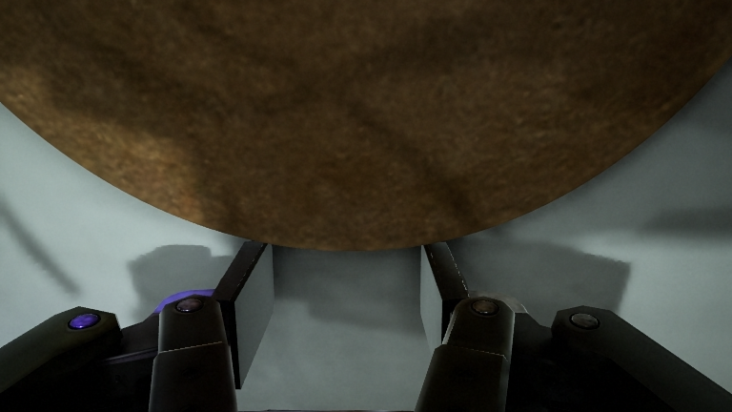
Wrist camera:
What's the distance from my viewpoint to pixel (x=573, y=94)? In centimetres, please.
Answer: 12.5 centimetres
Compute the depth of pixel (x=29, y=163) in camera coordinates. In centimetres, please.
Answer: 14.1 centimetres
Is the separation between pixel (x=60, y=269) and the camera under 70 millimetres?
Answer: No
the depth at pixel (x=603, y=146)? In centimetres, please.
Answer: 13.2 centimetres
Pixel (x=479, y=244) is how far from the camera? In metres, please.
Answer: 0.155 metres
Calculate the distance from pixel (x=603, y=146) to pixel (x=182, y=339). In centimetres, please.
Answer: 10.3 centimetres
